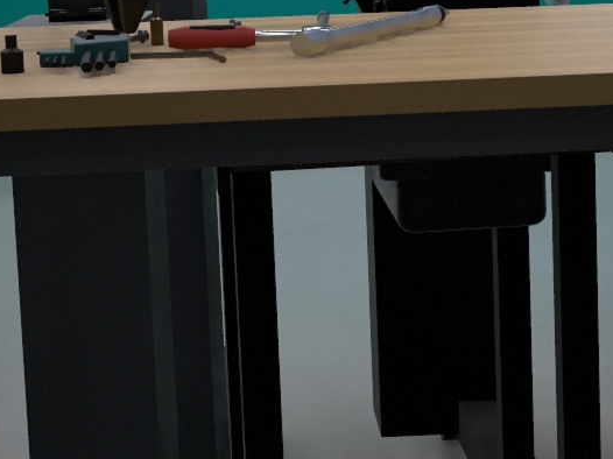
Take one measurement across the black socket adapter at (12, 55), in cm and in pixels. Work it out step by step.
Physical span ≈ 3.3 cm
Edges: (12, 34), (12, 74)
Span in the image = 74 - 34 = 40 px
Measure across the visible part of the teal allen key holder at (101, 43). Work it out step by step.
Physical span ≈ 7.8 cm
Edges: (39, 57), (130, 45)
Span in the image = √((130 - 39)² + (57 - 45)²) = 92 px
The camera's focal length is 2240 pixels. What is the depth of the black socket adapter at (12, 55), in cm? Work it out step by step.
Depth = focal length × physical span / span in the image = 2240 × 3.3 / 40 = 184.8 cm
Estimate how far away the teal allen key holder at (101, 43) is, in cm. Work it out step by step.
Depth = focal length × physical span / span in the image = 2240 × 7.8 / 92 = 189.9 cm
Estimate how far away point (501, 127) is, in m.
1.769
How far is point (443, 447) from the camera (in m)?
3.416
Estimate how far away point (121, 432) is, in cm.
238.9
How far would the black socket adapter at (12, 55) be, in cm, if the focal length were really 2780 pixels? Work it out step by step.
Depth = focal length × physical span / span in the image = 2780 × 3.3 / 40 = 229.3 cm
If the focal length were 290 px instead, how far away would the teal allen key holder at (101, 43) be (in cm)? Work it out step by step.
Depth = focal length × physical span / span in the image = 290 × 7.8 / 92 = 24.6 cm
